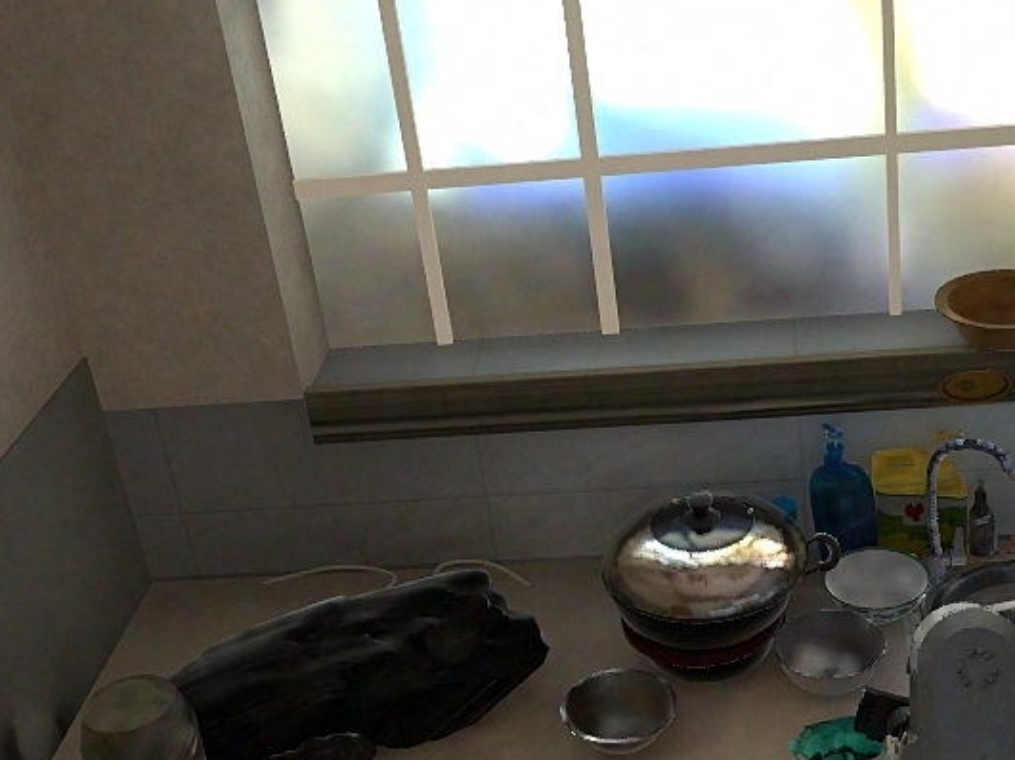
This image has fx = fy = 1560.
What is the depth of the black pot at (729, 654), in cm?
261.7
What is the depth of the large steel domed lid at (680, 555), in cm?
257.7
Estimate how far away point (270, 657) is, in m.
2.605
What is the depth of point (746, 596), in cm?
246.3
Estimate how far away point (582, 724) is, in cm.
250.7
